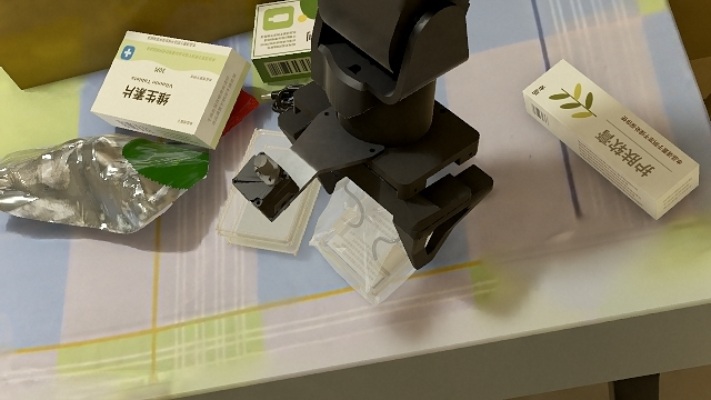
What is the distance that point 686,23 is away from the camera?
43.91 inches

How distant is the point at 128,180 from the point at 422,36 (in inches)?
11.04

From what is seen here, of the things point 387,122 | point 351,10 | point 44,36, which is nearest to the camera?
point 351,10

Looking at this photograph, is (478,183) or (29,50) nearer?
(478,183)

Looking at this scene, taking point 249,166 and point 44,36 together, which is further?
point 44,36

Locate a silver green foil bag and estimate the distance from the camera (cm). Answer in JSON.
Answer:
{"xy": [93, 193], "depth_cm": 75.3}

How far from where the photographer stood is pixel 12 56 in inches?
33.06

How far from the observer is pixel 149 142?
78.6 cm

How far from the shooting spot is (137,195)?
2.392 ft

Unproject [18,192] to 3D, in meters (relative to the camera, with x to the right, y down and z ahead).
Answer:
(-0.244, -0.005, 0.767)

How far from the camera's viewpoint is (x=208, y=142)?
0.761m

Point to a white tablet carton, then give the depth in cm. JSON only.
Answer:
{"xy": [178, 86], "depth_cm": 77.2}

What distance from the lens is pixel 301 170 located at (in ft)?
1.968

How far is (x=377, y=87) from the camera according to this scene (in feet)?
1.888

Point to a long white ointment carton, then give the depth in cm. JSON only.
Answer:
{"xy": [558, 103], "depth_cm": 70.6}

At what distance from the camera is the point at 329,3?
56.8 cm

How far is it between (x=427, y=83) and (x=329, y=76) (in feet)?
0.188

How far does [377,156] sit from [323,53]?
0.066 metres

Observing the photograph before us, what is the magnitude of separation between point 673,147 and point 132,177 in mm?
362

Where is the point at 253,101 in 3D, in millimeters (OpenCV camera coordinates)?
(-76, -73, 790)
